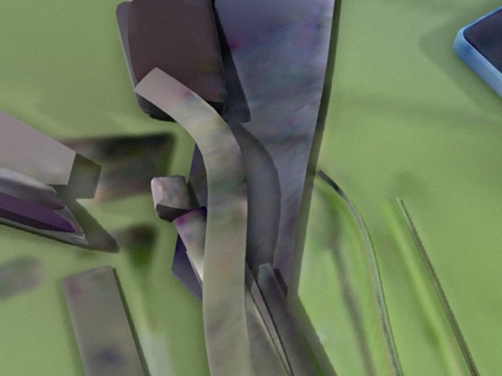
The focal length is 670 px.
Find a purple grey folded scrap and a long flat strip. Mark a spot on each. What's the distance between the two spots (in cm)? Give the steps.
Purple grey folded scrap: at (41, 210), depth ≈ 32.6 cm
Long flat strip: at (100, 345), depth ≈ 31.4 cm
Gap in the image plane ≈ 7.0 cm
Depth gap = 32.6 - 31.4 = 1.2 cm
Total distance = √(gap in the image plane² + depth gap²) = √(7.0² + 1.2²) = 7.1 cm
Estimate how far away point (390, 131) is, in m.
0.397
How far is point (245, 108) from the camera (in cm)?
38.9
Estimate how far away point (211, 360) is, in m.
0.304
